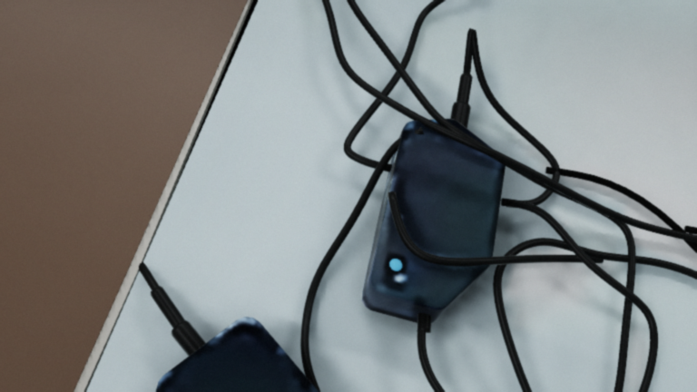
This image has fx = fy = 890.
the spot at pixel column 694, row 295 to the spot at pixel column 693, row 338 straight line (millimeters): 23
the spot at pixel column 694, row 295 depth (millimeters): 448
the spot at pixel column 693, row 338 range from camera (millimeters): 438
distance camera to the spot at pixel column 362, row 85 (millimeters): 451
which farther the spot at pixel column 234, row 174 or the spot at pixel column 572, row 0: spot at pixel column 572, row 0
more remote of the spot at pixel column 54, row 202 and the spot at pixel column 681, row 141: spot at pixel column 681, row 141
